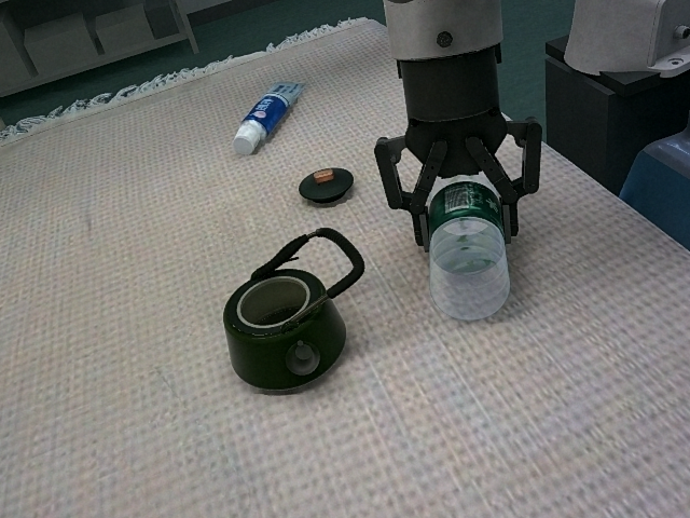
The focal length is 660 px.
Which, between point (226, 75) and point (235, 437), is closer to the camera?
point (235, 437)

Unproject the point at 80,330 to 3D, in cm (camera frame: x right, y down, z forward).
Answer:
(-25.2, 6.8, 62.9)

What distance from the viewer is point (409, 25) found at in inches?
19.06

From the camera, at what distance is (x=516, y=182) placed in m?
0.555

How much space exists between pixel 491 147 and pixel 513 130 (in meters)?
0.023

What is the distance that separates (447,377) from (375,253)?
17.1 centimetres

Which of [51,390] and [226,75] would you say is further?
[226,75]

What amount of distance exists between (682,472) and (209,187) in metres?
0.581

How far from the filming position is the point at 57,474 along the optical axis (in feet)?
1.635

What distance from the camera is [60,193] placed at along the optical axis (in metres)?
0.862

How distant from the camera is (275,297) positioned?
0.571 metres

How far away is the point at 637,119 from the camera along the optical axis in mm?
810

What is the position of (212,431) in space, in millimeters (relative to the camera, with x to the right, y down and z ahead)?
(-100, 130, 500)

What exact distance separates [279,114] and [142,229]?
25.0 centimetres

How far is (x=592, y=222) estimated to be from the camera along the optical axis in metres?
0.599

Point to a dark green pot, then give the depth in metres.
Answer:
(266, 338), 0.487 metres

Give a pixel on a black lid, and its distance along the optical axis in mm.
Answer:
[322,192], 703 mm

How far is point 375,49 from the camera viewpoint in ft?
3.379

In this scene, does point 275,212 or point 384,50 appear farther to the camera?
point 384,50
